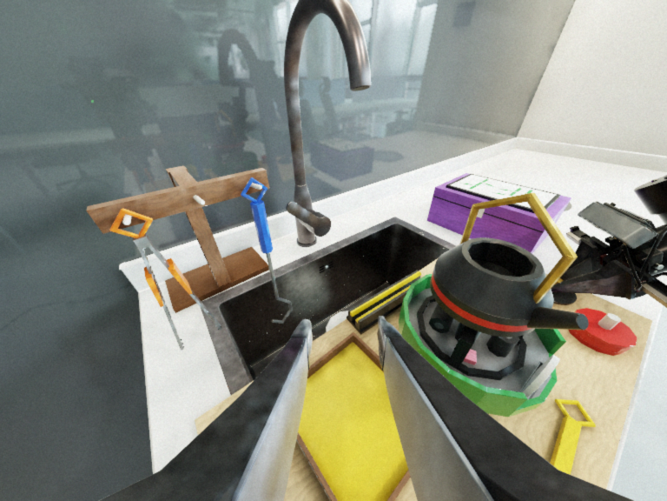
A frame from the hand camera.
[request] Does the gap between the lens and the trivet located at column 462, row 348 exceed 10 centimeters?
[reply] yes
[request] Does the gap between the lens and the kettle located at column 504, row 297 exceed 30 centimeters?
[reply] no
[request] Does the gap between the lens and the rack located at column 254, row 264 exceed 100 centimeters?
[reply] no
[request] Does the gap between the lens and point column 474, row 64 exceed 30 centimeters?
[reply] yes
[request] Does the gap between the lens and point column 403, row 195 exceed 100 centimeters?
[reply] no
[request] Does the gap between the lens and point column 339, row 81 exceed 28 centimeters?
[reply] yes
